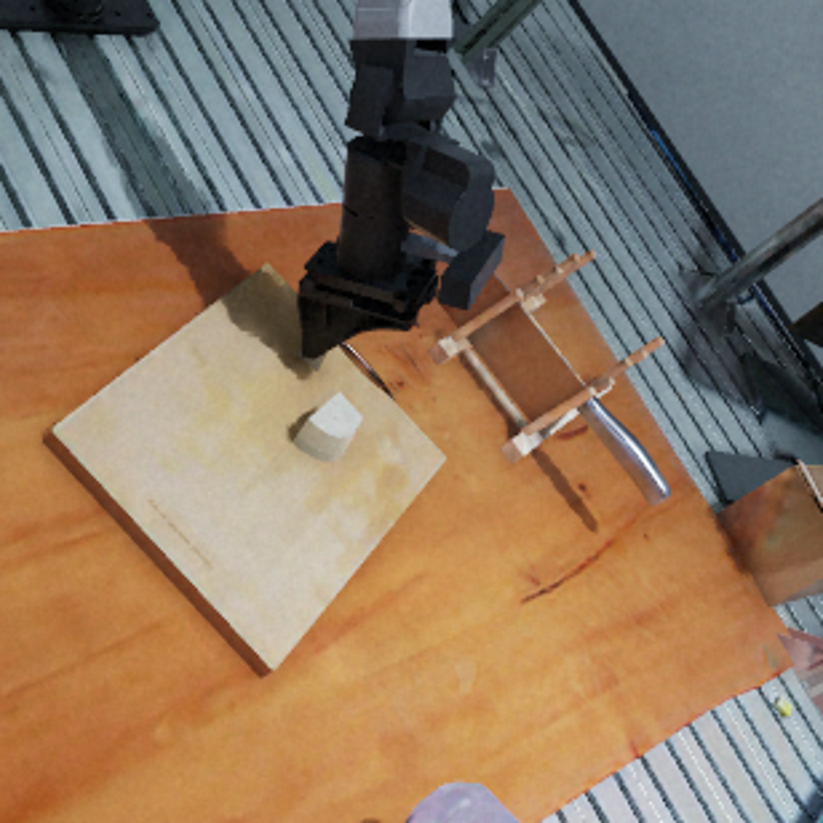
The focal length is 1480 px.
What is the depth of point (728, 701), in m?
1.432
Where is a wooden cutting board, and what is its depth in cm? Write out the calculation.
Location: (207, 490)
Edge pixels: (155, 348), (357, 568)
Apparent span = √((357 − 155)² + (568 − 348)²) = 299 px
Actual span ≈ 24.0 cm
Depth = focal length × actual span / apparent span = 1480 × 24.0 / 299 = 118.8 cm
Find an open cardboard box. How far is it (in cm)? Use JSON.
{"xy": [789, 562], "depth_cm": 154.0}
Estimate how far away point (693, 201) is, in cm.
200.7
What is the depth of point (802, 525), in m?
1.530
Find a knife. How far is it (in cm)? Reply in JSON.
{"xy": [527, 375], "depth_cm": 142.5}
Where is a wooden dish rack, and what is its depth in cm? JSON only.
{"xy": [597, 383], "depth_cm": 141.5}
